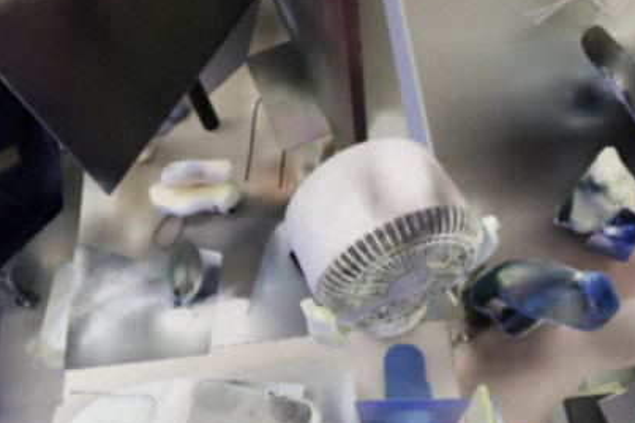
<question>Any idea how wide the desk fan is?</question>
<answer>0.222 m</answer>
